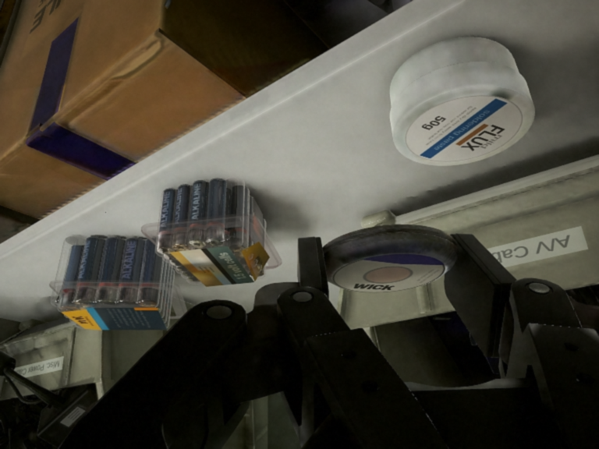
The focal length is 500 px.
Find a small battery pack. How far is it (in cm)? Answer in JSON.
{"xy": [191, 236], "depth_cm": 28.4}
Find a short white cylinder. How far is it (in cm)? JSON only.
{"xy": [481, 104], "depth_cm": 20.1}
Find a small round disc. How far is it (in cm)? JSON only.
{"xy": [412, 263], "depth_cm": 14.6}
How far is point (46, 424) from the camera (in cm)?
41.4
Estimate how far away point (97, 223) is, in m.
0.351
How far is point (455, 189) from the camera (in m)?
0.319
